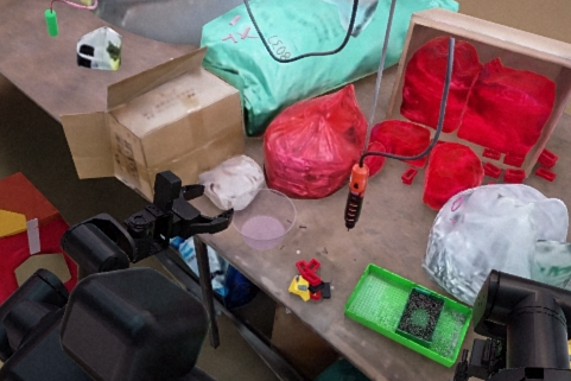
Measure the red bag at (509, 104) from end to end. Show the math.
Real size ≈ 22.3 cm
Edges: (492, 150), (523, 70)
Apparent size = √((523 - 492)² + (150 - 70)²) = 86 px
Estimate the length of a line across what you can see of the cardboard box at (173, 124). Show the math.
Real size ≈ 50.3 cm
Edges: (75, 166), (239, 97)
Apparent size = √((239 - 75)² + (166 - 97)²) = 178 px
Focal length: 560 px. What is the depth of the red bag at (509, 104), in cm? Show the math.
Distance from the camera = focal length × real size / apparent size = 560 × 22.3 / 86 = 145.2 cm
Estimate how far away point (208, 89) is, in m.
1.495
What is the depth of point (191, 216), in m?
1.150
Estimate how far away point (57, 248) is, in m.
1.898
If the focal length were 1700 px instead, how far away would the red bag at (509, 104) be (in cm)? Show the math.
Distance from the camera = focal length × real size / apparent size = 1700 × 22.3 / 86 = 440.8 cm
